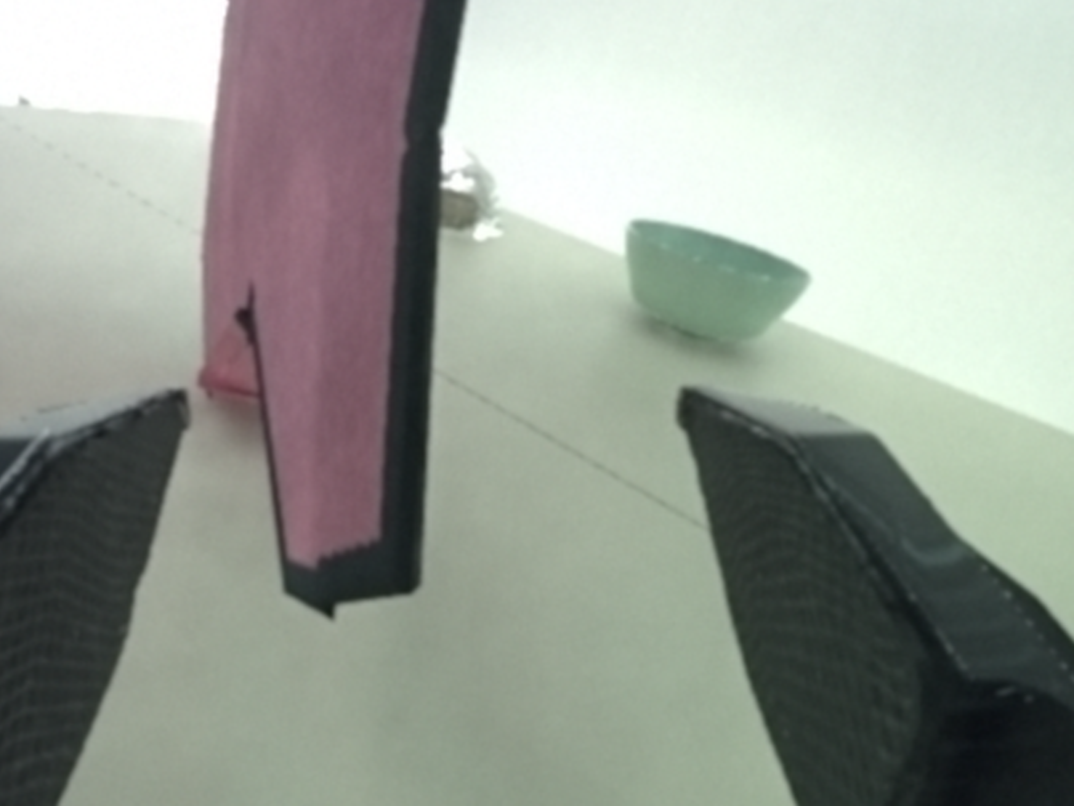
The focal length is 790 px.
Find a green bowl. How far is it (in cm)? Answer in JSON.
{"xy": [719, 291], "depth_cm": 51.3}
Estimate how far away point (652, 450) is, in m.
0.37
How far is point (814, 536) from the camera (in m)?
0.06
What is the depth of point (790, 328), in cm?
65.5
